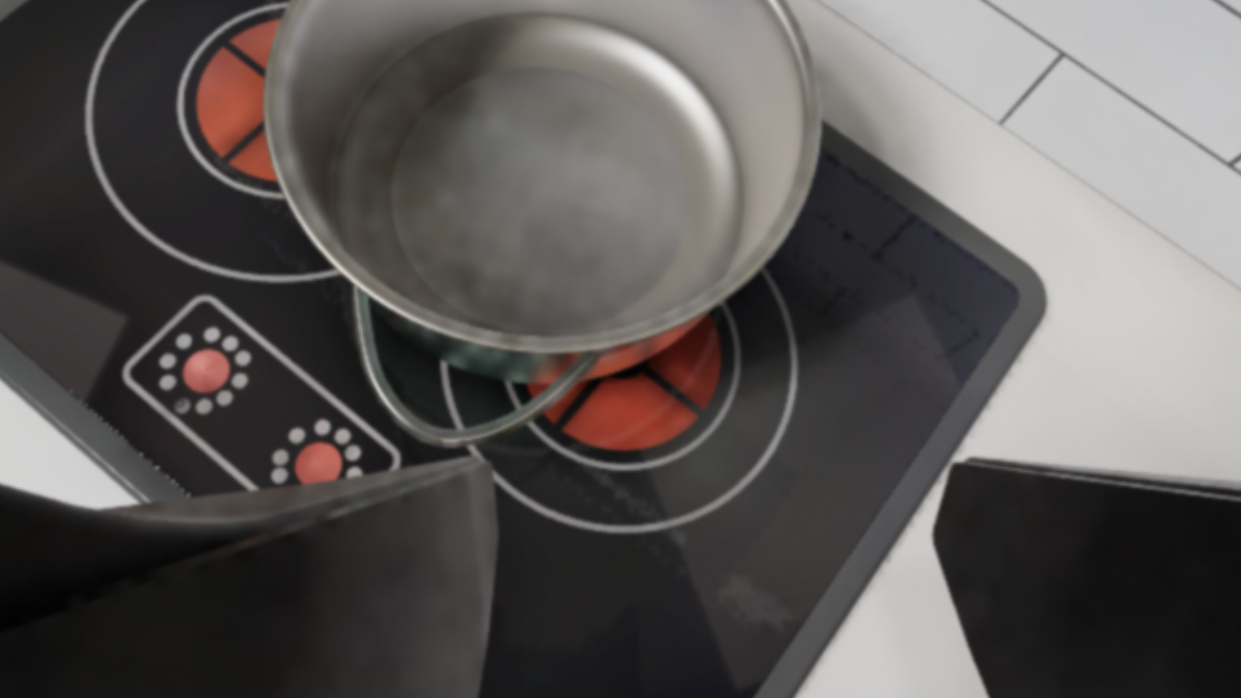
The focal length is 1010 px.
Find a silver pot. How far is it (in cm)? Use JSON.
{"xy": [498, 101], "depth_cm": 27.6}
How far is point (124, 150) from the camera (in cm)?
26.2
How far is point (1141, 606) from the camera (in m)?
0.068
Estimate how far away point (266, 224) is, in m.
0.259
